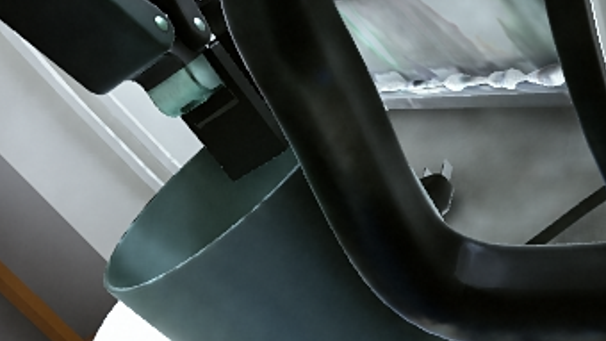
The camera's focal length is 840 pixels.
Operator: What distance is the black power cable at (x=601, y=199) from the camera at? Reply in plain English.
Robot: From the lens, the black power cable at (x=601, y=199) is about 31.0cm away.
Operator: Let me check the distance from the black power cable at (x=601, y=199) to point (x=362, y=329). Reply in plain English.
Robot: In the real scene, the black power cable at (x=601, y=199) and point (x=362, y=329) are separated by 14.2cm, point to point.
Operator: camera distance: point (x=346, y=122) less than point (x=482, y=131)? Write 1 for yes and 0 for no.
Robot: 1
